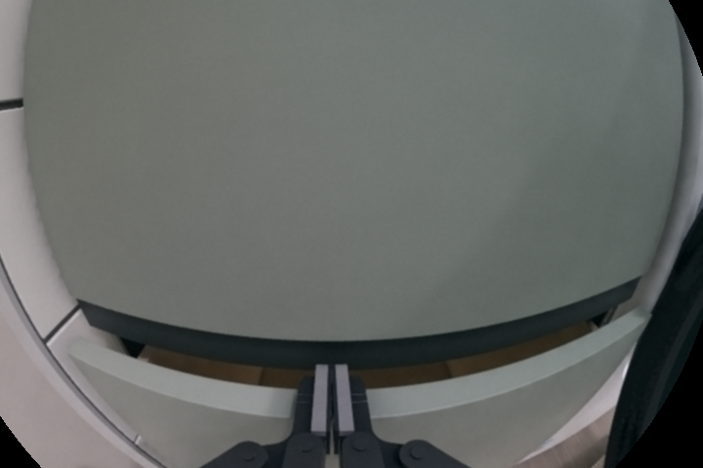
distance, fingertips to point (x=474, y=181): 104 millimeters
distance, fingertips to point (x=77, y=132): 161 millimeters
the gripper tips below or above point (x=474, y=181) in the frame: below
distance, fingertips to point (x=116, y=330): 141 millimeters
